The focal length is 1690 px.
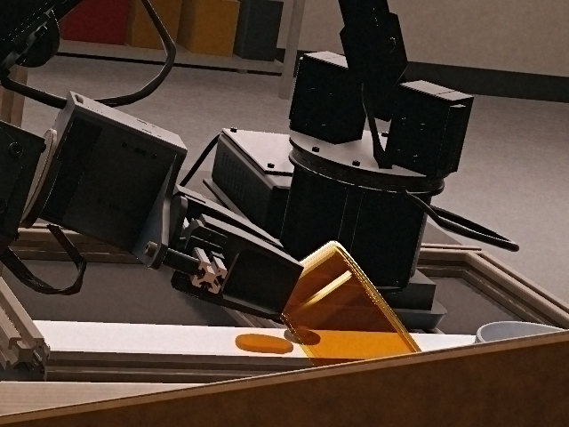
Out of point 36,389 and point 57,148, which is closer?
point 57,148

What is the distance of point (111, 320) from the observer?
1012 mm

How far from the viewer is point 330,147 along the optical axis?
3.300ft

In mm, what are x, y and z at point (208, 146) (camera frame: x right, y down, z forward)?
(-55, -49, 1222)

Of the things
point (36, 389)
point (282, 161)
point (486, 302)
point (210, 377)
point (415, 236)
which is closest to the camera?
point (36, 389)

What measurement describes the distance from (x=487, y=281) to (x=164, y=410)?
2.664ft

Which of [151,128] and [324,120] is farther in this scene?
[324,120]

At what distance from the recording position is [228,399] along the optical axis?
0.425 metres

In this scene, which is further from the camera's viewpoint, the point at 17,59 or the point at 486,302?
the point at 486,302

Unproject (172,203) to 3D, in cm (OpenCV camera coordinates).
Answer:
(-4.5, -0.4, 67.7)

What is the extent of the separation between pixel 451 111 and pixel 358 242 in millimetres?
94

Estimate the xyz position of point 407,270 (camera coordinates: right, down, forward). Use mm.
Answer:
(73, 34, 1007)

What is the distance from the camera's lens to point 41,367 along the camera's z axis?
908mm

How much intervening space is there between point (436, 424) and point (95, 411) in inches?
3.75

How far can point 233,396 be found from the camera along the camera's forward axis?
0.425 meters

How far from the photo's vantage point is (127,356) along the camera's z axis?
2.979 feet

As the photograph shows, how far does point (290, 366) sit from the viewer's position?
95.3 centimetres

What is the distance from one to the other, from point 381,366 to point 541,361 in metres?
0.048

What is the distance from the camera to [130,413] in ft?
1.363

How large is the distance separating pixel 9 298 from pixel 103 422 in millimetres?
556

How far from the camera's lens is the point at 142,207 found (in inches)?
26.36

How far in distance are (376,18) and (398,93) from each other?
4.9cm

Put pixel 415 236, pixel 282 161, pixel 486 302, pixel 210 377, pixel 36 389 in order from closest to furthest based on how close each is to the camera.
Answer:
pixel 36 389
pixel 210 377
pixel 415 236
pixel 282 161
pixel 486 302
